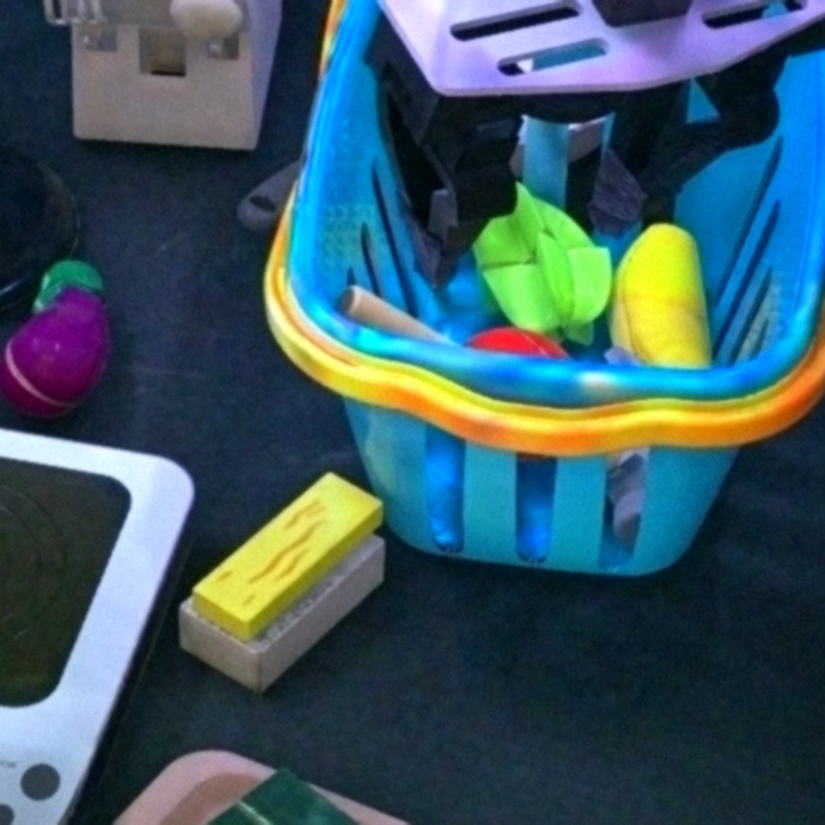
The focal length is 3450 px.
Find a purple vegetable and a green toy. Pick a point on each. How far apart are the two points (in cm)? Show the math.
Purple vegetable: at (61, 341), depth ≈ 127.0 cm
Green toy: at (568, 305), depth ≈ 129.5 cm
Difference in the image plane ≈ 18.9 cm
Depth difference = 129.5 - 127.0 = 2.5 cm
Total distance = √(difference in the image plane² + depth difference²) = √(18.9² + 2.5²) = 19.1 cm
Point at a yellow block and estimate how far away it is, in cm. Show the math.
Position in the image: (265, 586)
Edges: (263, 527), (312, 584)
Size in the image = √((312 - 263)² + (584 - 527)²) = 75 px
True size ≈ 2.7 cm
Distance = focal length × true size / size in the image = 3450 × 2.7 / 75 = 124.2 cm
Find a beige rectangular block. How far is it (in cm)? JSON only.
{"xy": [296, 633], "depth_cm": 119.4}
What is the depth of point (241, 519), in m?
1.256
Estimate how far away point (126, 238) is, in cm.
137.1
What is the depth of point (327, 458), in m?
1.281
